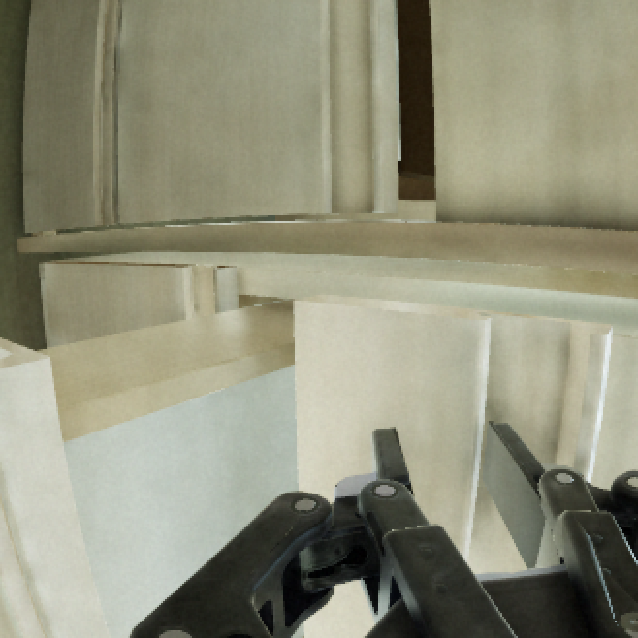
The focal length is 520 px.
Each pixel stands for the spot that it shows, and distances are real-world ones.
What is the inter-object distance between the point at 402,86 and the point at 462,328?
0.672 ft

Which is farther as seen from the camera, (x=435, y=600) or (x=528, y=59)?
(x=528, y=59)

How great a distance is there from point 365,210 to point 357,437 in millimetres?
152

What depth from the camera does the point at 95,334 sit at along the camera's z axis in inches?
18.84

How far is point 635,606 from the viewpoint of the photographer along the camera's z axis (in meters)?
0.06

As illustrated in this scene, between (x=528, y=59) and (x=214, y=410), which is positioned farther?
(x=214, y=410)

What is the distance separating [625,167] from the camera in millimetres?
209

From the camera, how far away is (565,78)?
8.56 inches

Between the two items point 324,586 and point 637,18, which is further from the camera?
point 637,18

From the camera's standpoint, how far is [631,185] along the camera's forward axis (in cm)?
20.9

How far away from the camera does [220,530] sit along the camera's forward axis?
1.094 feet

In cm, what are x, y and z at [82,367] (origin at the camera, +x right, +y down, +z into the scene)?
(-9.9, 2.0, 20.3)

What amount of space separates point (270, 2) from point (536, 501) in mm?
317

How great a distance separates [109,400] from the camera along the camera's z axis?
169 mm

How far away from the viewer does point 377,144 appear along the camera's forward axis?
0.884 ft

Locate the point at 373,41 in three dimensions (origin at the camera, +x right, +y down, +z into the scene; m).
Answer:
(0.029, -0.152, 0.259)

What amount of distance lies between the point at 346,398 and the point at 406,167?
17.8 centimetres
